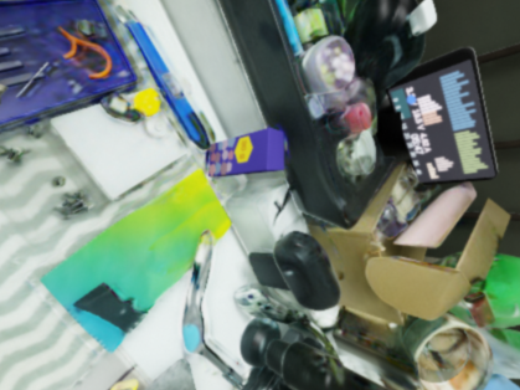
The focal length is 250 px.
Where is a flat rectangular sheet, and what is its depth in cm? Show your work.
Position in the image: (135, 266)
Edges: (117, 221), (173, 284)
Size in the image = sqrt((173 - 117)^2 + (284 - 221)^2) = 84 px
Physical size ≈ 7.5 cm
Distance from the camera = focal length * physical size / size in the image = 250 * 7.5 / 84 = 22.3 cm
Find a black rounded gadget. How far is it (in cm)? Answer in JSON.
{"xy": [314, 290], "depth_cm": 21.2}
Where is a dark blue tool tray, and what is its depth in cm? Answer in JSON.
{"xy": [15, 41], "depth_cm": 16.6}
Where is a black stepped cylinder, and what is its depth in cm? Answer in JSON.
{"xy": [333, 381], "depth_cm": 21.4}
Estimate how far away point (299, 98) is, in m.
0.196
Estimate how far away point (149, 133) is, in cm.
21.7
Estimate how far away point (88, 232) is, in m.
0.190
